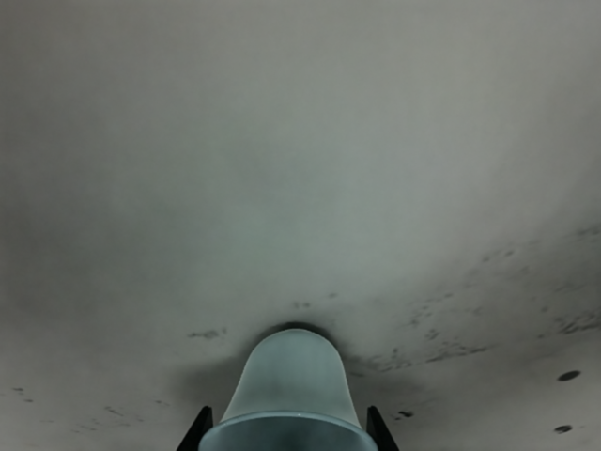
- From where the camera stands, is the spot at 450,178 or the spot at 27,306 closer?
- The spot at 450,178, I think.
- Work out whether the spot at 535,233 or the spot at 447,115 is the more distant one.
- The spot at 535,233 is the more distant one.
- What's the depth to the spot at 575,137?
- 8.1 centimeters.
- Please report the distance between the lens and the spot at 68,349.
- Around 12.7 centimeters.
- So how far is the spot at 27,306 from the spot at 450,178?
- 16.6 centimeters
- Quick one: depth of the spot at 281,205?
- Estimated at 9.1 centimeters.
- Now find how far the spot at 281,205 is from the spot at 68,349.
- approx 12.3 centimeters
